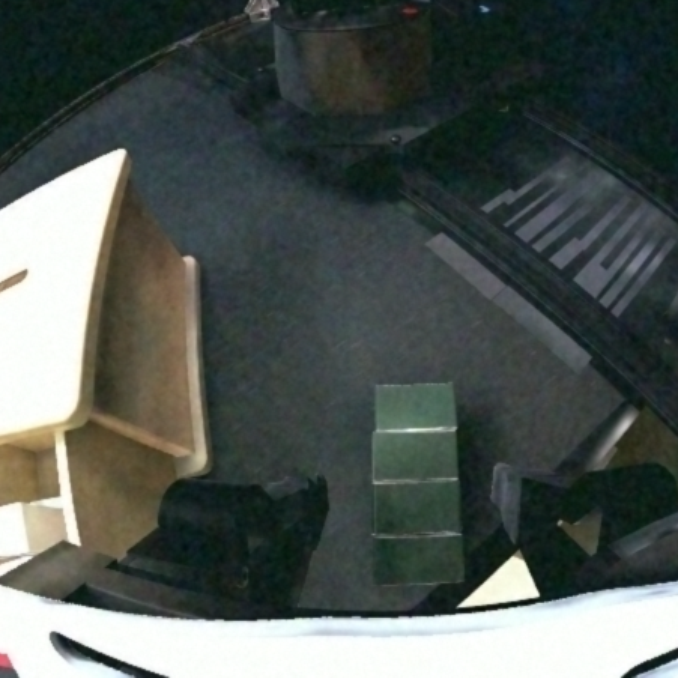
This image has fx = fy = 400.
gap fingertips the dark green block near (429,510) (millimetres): 16
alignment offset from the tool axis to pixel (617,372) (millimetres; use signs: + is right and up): [128, 38]
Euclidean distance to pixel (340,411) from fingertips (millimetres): 76
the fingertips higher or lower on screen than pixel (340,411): lower
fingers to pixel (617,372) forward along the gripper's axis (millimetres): 65
